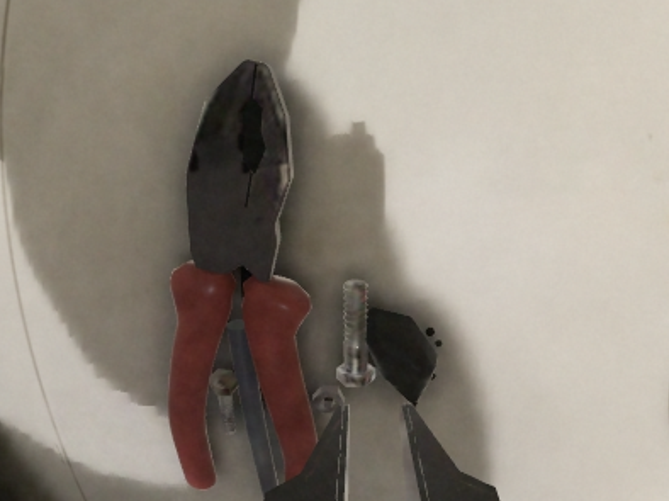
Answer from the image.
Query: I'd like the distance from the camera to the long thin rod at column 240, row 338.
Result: 5.7in or so.
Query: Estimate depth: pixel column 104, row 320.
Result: Its depth is about 6.1in.
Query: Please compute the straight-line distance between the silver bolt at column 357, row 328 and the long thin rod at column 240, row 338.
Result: Looks like 1.6in.
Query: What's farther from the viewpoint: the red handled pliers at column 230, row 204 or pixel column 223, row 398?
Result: I think pixel column 223, row 398.
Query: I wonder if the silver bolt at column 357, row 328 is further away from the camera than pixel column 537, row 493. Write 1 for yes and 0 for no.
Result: 0
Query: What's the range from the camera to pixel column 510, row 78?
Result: Maybe 4.8in.
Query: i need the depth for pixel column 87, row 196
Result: Looks like 5.5in.
